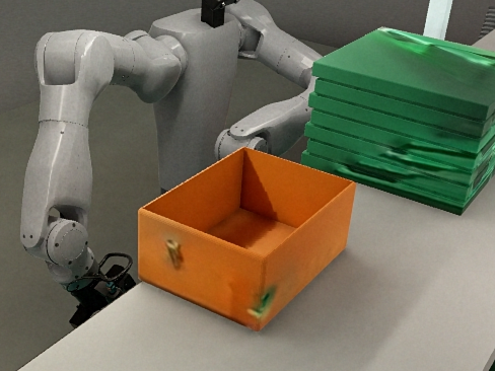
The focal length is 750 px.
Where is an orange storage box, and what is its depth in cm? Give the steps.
Position in the image: (268, 204)
Endpoints: (145, 205), (328, 264)
Apparent span = sqrt((328 - 145)**2 + (264 - 205)**2) = 192 px
True span ~ 25.3 cm
Depth = focal length * true span / apparent span = 750 * 25.3 / 192 = 98.8 cm
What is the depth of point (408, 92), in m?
1.109
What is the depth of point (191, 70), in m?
1.629
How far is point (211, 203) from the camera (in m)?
1.036
